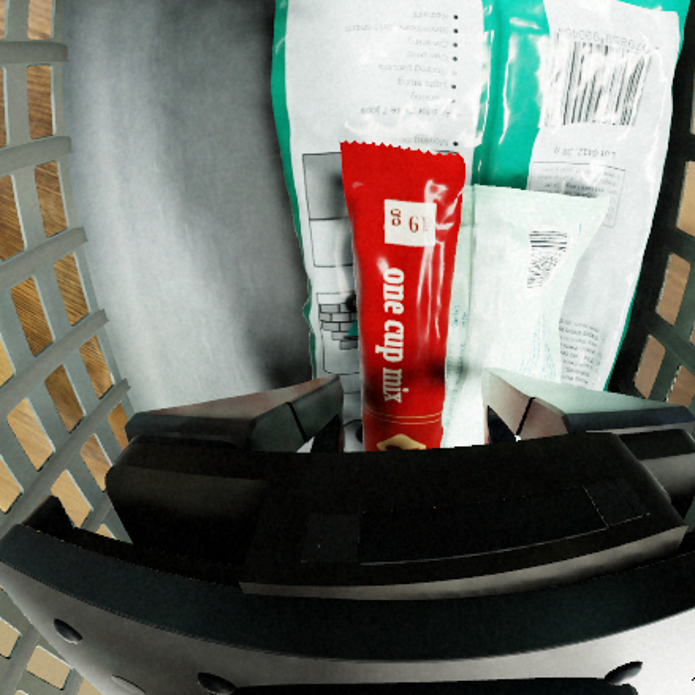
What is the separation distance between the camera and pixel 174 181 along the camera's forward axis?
147 millimetres

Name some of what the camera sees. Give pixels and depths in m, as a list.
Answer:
- red coffee stick packet (423, 206): 0.100 m

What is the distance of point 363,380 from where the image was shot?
13.9 centimetres

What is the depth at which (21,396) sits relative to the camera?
12.1 cm

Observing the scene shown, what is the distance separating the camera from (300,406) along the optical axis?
0.078m

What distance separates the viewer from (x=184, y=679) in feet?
0.114

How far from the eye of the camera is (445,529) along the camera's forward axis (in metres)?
0.037

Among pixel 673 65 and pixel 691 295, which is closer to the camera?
pixel 673 65

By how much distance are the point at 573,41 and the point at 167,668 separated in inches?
6.19

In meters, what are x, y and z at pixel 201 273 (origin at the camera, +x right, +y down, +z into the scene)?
(-0.061, -0.029, 0.167)

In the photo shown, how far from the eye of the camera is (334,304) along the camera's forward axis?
0.477 ft

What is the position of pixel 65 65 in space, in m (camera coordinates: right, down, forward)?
(-0.111, -0.097, 0.109)

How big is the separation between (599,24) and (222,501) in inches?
5.71

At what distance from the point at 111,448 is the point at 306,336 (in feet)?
0.349

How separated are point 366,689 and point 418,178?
99 millimetres

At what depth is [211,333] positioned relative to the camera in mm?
182

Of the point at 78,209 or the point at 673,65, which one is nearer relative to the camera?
the point at 673,65

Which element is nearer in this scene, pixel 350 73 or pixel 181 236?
pixel 350 73
